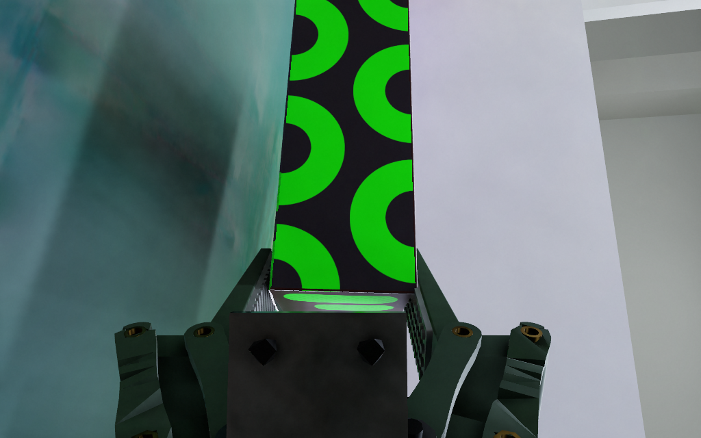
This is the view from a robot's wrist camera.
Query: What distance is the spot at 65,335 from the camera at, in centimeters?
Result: 19.7 cm
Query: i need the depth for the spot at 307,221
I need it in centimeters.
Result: 18.2 cm
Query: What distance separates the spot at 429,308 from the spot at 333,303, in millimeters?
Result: 46 mm
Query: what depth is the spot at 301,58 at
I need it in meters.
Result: 0.211 m
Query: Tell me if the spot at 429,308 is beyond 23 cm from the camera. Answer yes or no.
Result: no
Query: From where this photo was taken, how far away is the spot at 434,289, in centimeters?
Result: 17.0 cm
